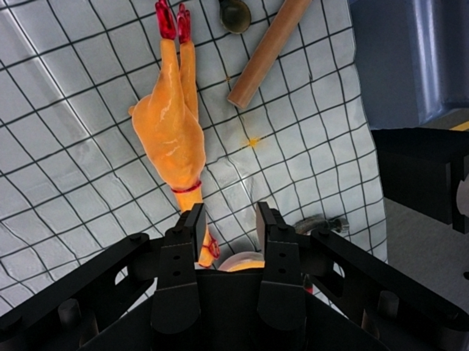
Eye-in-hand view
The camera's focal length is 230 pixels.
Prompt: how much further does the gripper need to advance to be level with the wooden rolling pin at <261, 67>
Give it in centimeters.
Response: Close to 15.6 centimeters.

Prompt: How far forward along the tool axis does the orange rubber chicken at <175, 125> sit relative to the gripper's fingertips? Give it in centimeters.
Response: 9.6 centimeters from the fingertips.

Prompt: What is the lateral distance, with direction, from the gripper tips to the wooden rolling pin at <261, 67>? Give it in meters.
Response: 0.037 meters right, more or less.

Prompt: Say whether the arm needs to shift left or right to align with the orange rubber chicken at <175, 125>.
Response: It's left for the orange rubber chicken at <175, 125>.

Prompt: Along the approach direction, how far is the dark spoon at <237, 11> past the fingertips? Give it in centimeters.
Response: Looks like 16.9 centimeters.

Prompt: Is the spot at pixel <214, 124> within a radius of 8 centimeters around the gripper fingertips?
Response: no

